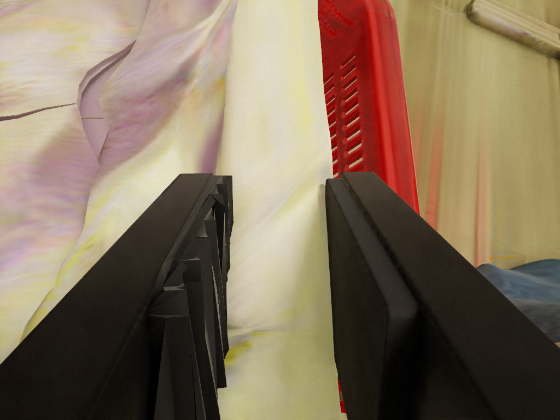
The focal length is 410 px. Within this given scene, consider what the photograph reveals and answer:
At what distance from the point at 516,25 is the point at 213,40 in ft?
1.284

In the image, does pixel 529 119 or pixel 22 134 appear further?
pixel 529 119

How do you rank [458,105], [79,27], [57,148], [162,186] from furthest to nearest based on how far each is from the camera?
1. [458,105]
2. [79,27]
3. [57,148]
4. [162,186]

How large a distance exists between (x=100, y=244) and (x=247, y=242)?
0.047 metres

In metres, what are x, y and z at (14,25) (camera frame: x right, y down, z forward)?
(-0.093, -0.064, 0.144)

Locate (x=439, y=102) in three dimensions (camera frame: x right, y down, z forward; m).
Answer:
(0.132, -0.089, 0.341)

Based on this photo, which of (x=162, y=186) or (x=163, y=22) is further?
(x=163, y=22)

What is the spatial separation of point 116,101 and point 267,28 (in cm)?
7.1

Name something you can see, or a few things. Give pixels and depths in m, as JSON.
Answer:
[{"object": "wooden drying rack", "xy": [508, 21], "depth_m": 0.392}]

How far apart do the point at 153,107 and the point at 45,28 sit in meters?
0.057

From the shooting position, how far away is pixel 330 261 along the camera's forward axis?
74 millimetres

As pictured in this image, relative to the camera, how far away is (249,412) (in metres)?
0.065

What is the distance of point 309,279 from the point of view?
0.073 metres

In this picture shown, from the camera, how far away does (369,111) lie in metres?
0.182

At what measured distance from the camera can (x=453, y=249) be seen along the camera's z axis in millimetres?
47

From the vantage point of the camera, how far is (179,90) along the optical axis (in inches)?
4.71

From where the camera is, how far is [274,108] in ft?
0.271

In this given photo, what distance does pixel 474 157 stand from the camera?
0.328 m
